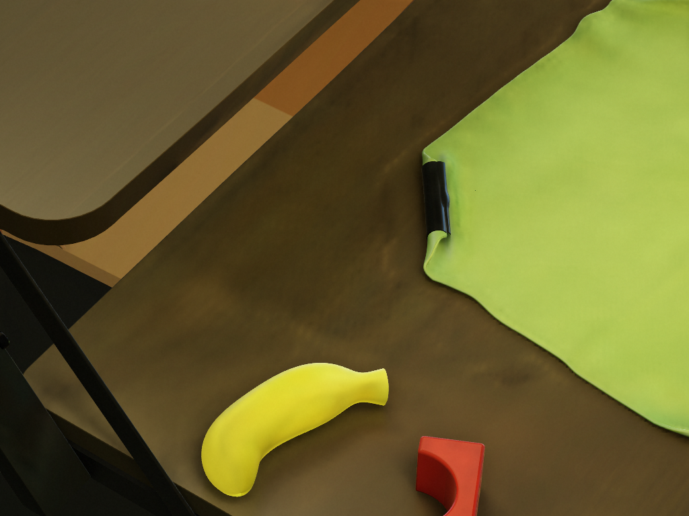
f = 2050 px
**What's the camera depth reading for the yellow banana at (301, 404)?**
About 35.8 inches.

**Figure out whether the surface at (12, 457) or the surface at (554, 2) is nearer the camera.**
The surface at (12, 457) is the nearer one.

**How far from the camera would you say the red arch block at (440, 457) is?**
Around 34.8 inches.

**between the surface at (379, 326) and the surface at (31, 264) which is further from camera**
Probably the surface at (31, 264).

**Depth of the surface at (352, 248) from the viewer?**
About 39.8 inches from the camera.

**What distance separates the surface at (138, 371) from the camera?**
The surface at (138, 371) sits about 37.5 inches away.

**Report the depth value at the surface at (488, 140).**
Its depth is about 41.8 inches.

